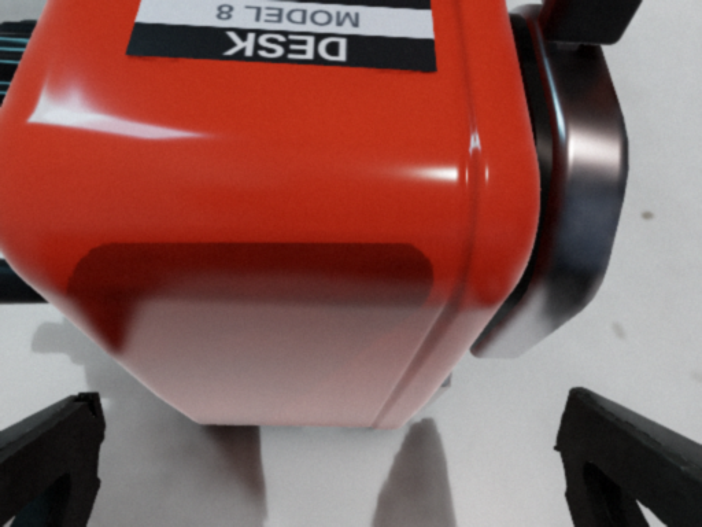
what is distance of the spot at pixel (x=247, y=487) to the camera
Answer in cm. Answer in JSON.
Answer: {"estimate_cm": 14.0}
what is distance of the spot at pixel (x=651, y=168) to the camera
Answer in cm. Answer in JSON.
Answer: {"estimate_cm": 20.1}
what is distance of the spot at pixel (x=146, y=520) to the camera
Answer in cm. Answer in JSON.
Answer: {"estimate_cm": 13.5}
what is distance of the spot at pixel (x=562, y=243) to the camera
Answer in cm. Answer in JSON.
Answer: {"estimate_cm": 6.2}
